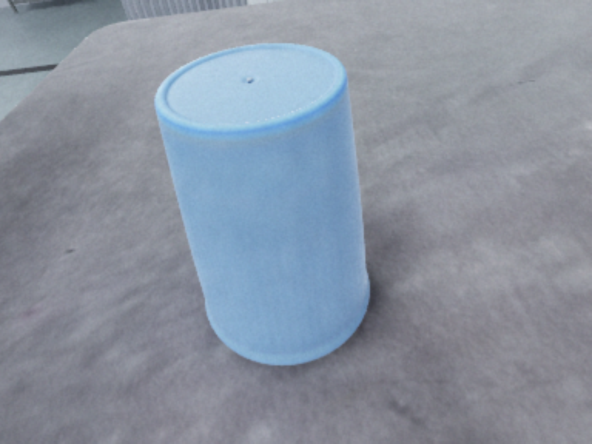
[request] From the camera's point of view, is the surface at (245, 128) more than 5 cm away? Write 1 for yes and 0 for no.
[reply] 1
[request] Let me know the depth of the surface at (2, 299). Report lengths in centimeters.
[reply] 18.4
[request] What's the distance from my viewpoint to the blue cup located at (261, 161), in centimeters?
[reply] 8.6
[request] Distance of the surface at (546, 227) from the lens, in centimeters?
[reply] 19.0
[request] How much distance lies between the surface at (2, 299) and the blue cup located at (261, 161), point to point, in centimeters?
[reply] 19.0
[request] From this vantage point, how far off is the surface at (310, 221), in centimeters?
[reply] 10.2
